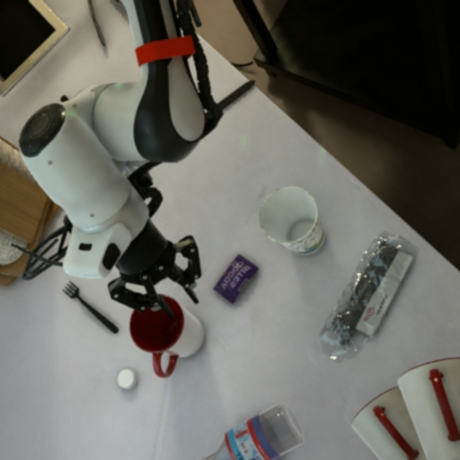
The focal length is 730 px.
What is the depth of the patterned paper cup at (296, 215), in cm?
103.9
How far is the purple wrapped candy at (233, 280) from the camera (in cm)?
111.9
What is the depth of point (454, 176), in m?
1.955
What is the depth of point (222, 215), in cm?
118.9
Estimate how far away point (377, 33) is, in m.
2.038
